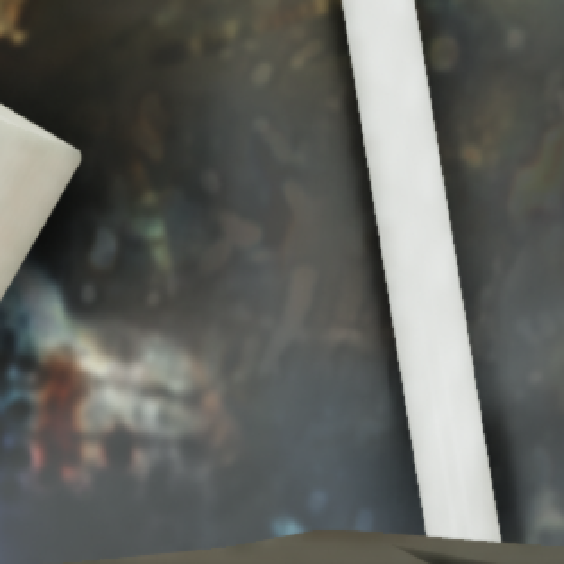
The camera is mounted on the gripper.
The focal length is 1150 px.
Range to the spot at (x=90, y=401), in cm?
17.5cm.

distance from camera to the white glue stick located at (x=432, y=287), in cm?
16.4cm.

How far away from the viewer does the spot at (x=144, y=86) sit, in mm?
172mm.

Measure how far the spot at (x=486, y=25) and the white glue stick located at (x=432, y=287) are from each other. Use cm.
4.1cm.

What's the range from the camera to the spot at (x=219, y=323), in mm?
174mm.

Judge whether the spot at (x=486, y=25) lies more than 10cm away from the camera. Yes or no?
Yes.

